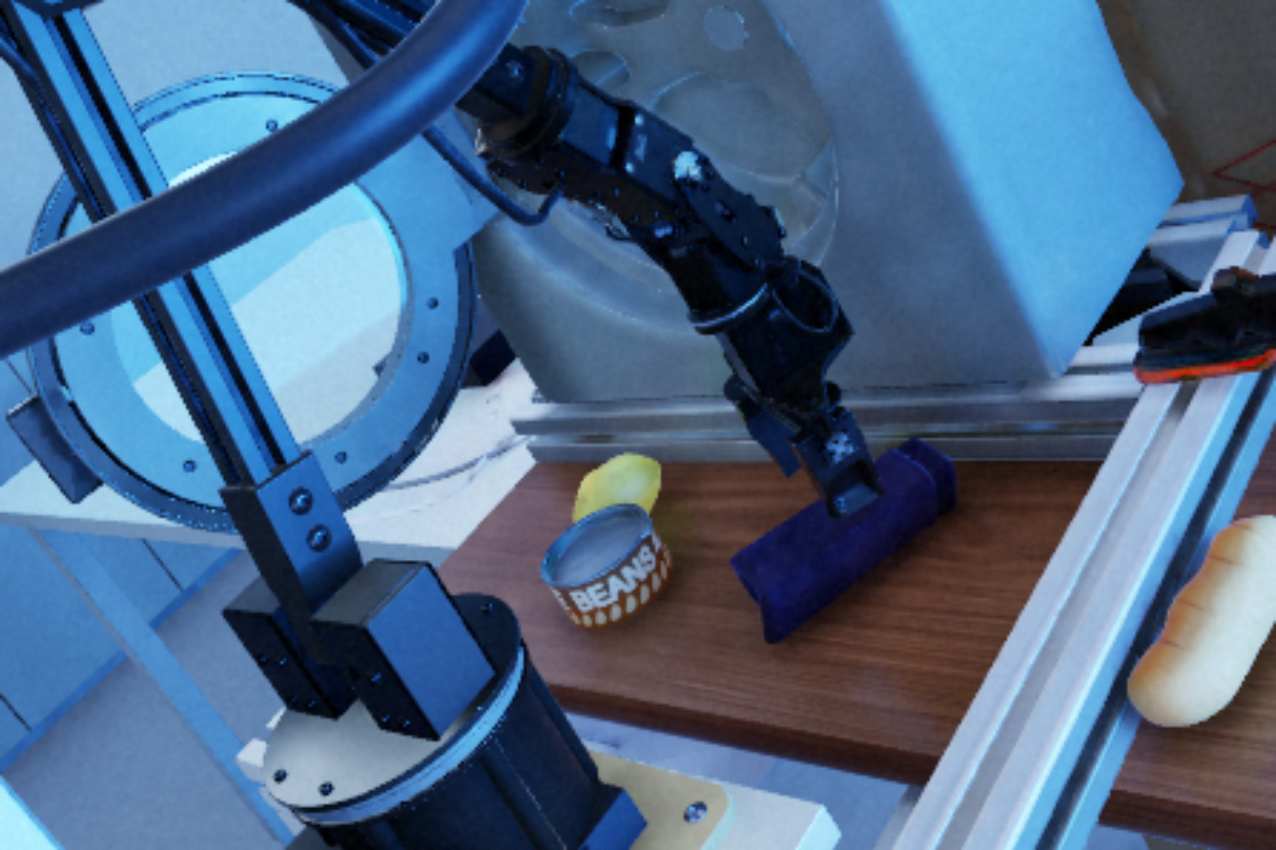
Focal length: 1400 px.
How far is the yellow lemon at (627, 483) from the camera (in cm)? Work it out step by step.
True size ≈ 4.8 cm
Edge pixels: (577, 490), (660, 480)
Size in the image = √((660 - 577)² + (490 - 480)²) = 84 px
Depth = focal length · true size / size in the image = 1400 · 4.8 / 84 = 80.0 cm
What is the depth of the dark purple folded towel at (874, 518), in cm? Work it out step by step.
True size ≈ 11.3 cm
Edge pixels: (753, 600), (952, 466)
Size in the image = √((952 - 753)² + (600 - 466)²) = 240 px
Depth = focal length · true size / size in the image = 1400 · 11.3 / 240 = 65.9 cm
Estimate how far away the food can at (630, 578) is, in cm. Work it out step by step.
True size ≈ 6.3 cm
Edge pixels: (569, 615), (671, 555)
Size in the image = √((671 - 569)² + (615 - 555)²) = 118 px
Depth = focal length · true size / size in the image = 1400 · 6.3 / 118 = 74.7 cm
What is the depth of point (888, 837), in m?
0.544
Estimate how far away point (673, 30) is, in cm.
82.0
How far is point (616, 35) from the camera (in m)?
0.850
